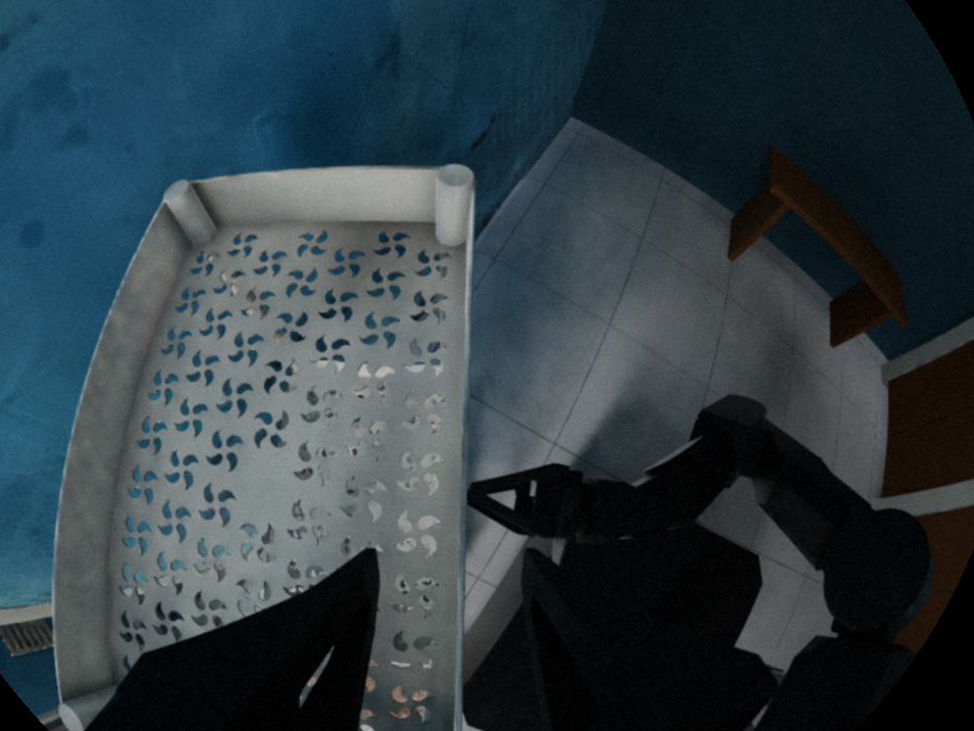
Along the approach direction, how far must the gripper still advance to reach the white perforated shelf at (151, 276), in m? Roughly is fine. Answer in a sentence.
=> Projected onto the approach axis, the distance from the fingertips to the white perforated shelf at (151, 276) comes to 0.09 m.
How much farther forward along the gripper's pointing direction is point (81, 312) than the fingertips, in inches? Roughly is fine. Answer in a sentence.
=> Only counting the approach direction, point (81, 312) is forward of the fingertip plane by 4 in.
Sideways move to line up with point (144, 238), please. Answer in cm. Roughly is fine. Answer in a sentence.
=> The lateral shift required before the jaws line up with point (144, 238) is 17 cm left.
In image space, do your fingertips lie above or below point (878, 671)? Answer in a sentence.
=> The fingertips appear above point (878, 671) in the frame.
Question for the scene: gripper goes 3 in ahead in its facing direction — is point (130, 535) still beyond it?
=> no
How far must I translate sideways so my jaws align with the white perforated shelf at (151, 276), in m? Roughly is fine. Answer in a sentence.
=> The side offset from the fingertips to the white perforated shelf at (151, 276) works out to 0.17 m left.
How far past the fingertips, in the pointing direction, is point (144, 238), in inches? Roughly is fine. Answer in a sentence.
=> Measured along the approach axis, the fingertips are short of point (144, 238) by 3 in.
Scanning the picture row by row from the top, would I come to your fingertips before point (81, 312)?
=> No.
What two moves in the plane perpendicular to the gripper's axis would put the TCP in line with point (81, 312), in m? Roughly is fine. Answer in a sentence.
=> To center point (81, 312) on the tool axis, the gripper moves 0.26 m left and 0.07 m up.
